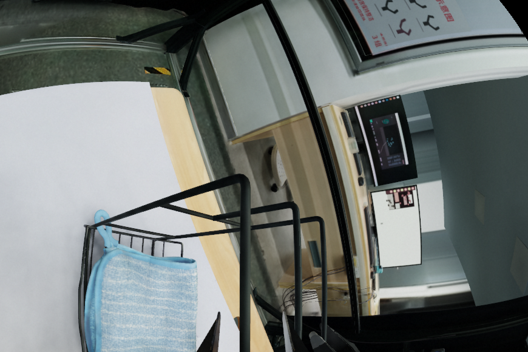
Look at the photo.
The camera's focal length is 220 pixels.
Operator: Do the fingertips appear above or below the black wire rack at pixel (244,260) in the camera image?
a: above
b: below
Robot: b
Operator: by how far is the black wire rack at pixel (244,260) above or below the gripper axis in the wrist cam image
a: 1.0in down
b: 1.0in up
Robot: b
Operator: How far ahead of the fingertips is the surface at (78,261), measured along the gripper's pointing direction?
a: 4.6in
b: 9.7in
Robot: a
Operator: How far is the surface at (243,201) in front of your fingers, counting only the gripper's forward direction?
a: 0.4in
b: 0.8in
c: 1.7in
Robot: b
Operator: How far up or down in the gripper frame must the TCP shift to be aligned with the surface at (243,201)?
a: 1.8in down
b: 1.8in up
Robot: b
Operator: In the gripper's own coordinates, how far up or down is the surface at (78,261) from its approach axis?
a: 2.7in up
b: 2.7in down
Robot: b
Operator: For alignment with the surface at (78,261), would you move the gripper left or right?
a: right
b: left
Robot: b
